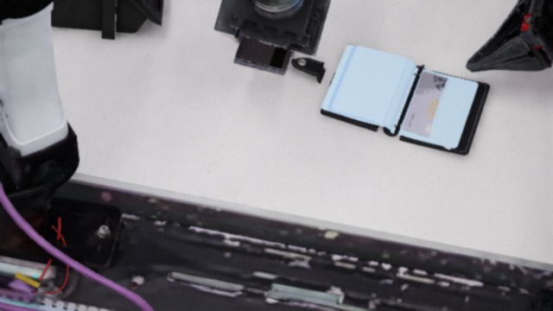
- Looking at this photo, what's the depth of the gift card at x=428, y=85 (meters)?
- 2.03 m.
- distance from camera to point x=252, y=13 (meters)?
- 1.86 m.
- farther from camera: point x=17, y=25 than point x=138, y=1?
- No.
- Point x=507, y=299 is how far from the gift card at x=428, y=85 (meters)?
- 0.27 m.
